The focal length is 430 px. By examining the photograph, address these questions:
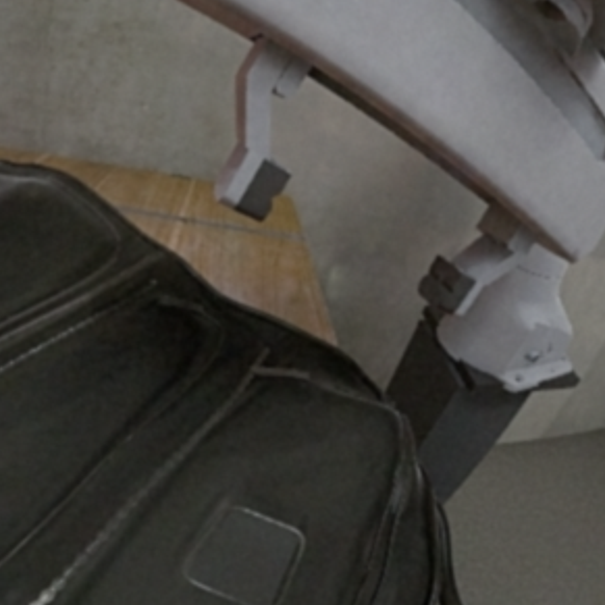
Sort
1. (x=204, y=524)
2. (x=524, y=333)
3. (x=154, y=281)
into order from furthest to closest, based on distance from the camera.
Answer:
(x=524, y=333) > (x=154, y=281) > (x=204, y=524)

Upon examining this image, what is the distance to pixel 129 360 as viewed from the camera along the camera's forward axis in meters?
0.205

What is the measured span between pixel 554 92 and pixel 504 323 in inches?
16.10

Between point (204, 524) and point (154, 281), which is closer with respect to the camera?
point (204, 524)

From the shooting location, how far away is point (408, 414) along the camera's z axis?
2.000ft

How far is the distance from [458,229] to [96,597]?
1.066 meters

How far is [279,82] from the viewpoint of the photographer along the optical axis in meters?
0.101

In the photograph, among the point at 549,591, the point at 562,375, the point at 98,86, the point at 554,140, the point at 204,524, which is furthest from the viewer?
the point at 549,591

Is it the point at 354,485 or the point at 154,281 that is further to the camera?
the point at 154,281

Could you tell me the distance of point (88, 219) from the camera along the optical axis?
253 millimetres

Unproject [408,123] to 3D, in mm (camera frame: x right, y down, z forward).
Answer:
(31, -49, 111)

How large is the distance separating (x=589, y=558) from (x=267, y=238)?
5.350 ft

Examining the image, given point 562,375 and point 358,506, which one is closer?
point 358,506

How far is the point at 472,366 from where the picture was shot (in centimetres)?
51.5

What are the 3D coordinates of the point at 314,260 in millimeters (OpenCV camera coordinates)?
(30, -99, 1029)

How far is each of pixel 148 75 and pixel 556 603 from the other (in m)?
1.884

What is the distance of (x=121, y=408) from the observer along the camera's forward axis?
0.612 ft

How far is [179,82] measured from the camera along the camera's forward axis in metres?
0.762

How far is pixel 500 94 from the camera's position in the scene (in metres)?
0.112

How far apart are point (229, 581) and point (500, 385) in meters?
0.445

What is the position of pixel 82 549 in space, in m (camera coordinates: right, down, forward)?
(-0.078, 0.098, 0.132)

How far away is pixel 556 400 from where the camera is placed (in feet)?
5.034

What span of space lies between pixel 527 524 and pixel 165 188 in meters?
1.600
